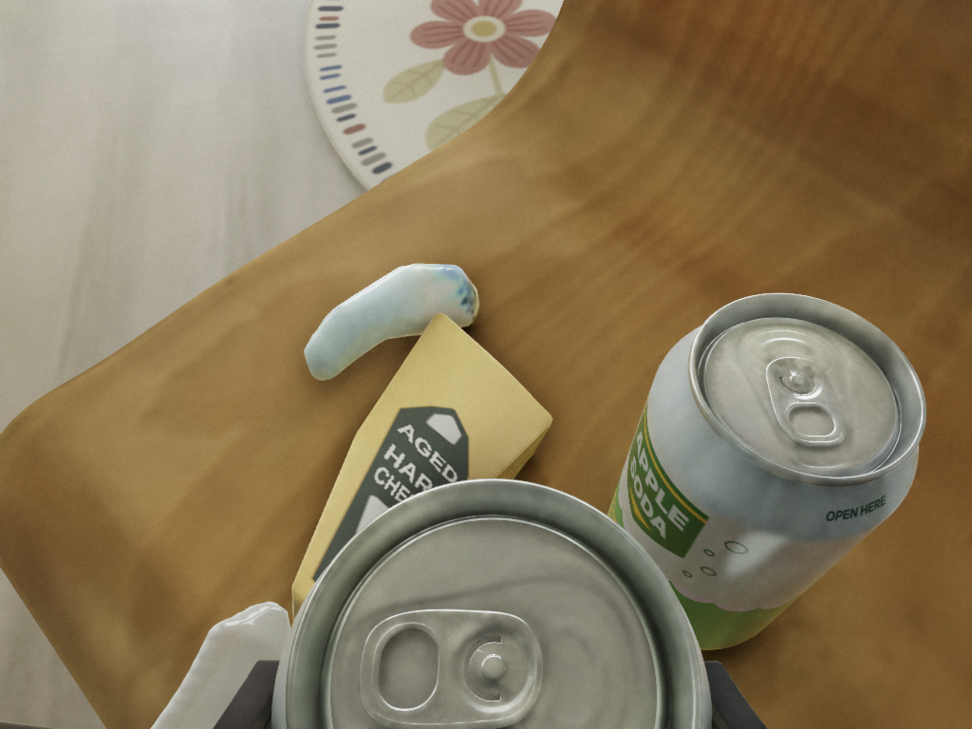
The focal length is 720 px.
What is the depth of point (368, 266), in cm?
33.7
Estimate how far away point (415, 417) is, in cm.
27.2
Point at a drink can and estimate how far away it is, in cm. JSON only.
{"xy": [794, 391], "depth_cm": 17.2}
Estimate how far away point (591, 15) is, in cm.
37.3
